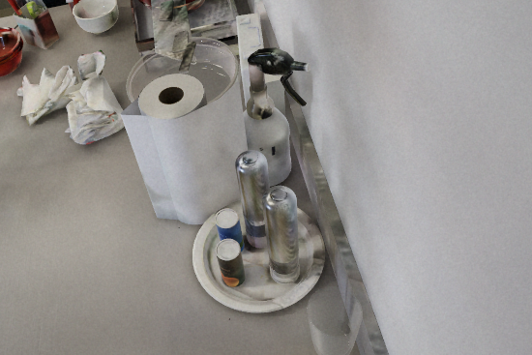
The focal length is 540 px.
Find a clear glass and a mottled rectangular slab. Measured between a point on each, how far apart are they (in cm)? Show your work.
Clear glass: pixel (330, 331), depth ≈ 83.4 cm
Mottled rectangular slab: pixel (164, 33), depth ≈ 131.5 cm
Difference across the image ≈ 63.3 cm
Depth difference = 131.5 − 83.4 = 48.1 cm
Straight-line distance = √(difference across the image² + depth difference²) = √(63.3² + 48.1²) = 79.5 cm
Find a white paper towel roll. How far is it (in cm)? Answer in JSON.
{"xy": [189, 142], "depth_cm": 86.4}
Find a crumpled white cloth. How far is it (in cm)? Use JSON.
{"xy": [50, 86], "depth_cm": 131.7}
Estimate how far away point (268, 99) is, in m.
0.94
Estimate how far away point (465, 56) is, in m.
0.35
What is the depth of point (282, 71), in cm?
85.6
